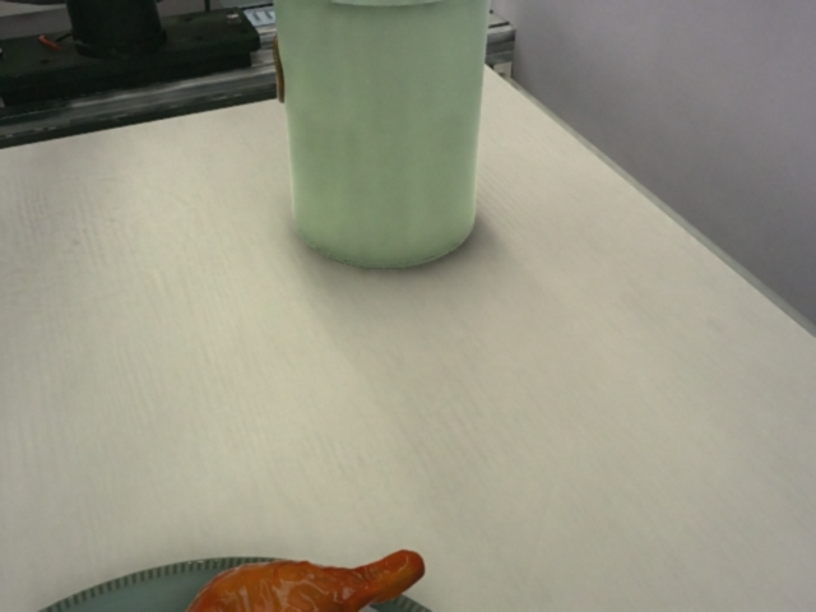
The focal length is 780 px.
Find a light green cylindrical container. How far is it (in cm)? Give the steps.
Pixel: (397, 131)
Edges: (287, 134), (479, 134)
Size in pixels = 479 - 287 = 192 px
True size ~ 9.9 cm
Depth = focal length * true size / size in pixels = 780 * 9.9 / 192 = 40.2 cm
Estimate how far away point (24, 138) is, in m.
0.548
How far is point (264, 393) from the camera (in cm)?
35.4
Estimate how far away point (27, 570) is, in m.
0.287
